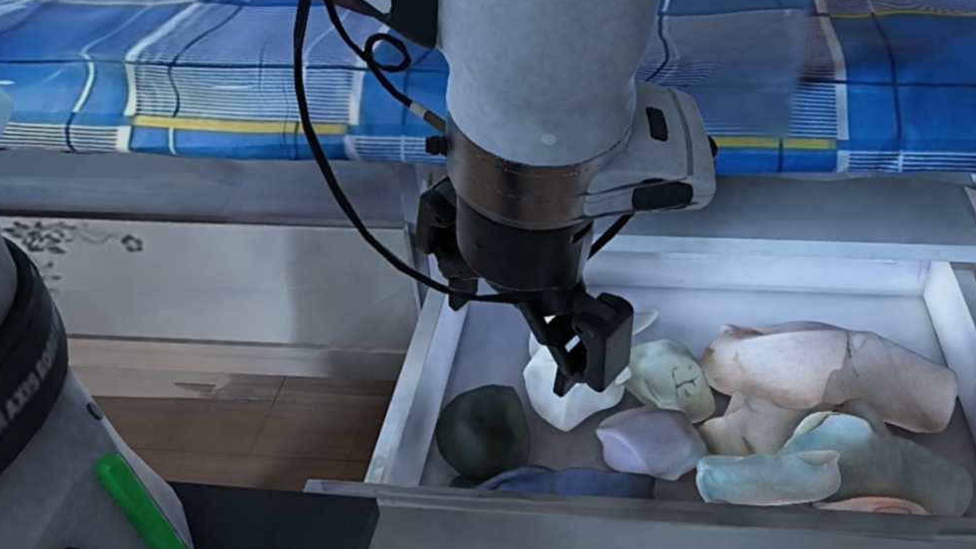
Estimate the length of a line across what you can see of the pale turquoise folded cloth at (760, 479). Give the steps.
True size: about 9.6 cm
Opposite edges: (696, 483), (839, 475)
Size in pixels = sqrt((839 - 696)^2 + (483 - 475)^2) = 143 px
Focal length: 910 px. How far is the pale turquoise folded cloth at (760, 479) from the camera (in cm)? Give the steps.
Distance from the camera = focal length * true size / size in pixels = 910 * 9.6 / 143 = 61.1 cm
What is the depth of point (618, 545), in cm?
54.2
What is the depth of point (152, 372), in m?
0.997
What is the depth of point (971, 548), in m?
0.513
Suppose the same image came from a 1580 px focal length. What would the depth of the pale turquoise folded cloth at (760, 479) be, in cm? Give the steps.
Distance from the camera = focal length * true size / size in pixels = 1580 * 9.6 / 143 = 106.1 cm
